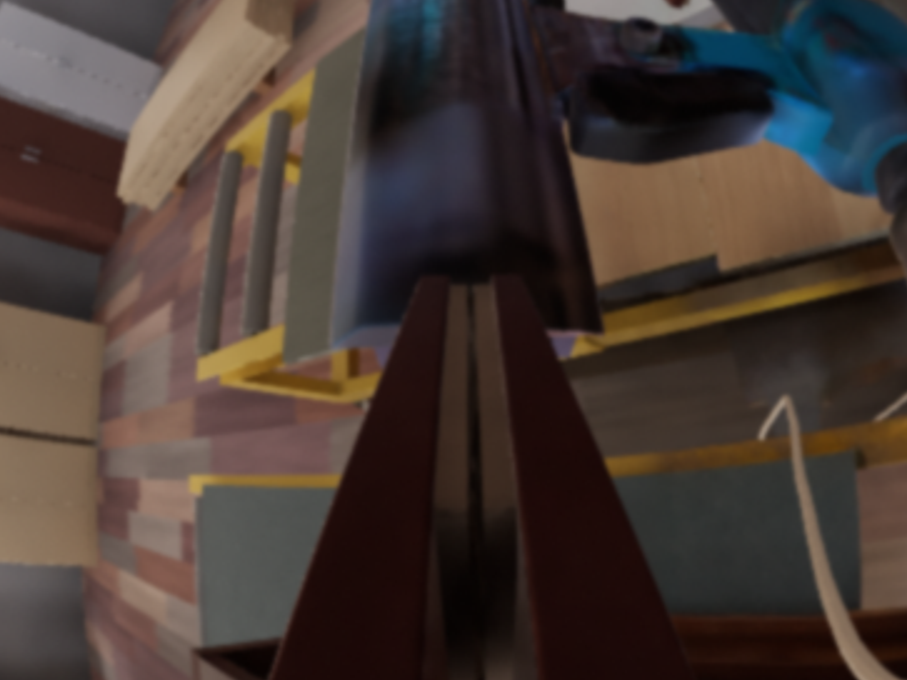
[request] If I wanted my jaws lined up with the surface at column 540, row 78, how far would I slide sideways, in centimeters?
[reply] right 1.3
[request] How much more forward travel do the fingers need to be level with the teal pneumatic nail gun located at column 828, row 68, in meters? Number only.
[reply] 0.042
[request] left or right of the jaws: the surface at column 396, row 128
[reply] left
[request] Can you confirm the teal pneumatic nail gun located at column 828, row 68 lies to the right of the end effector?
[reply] Yes.
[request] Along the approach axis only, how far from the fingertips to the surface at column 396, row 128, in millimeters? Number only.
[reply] 27
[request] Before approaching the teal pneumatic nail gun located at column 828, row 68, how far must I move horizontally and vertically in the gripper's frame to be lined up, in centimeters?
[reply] right 7.3, up 4.4
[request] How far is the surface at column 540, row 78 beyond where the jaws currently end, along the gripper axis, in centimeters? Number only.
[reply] 4.6
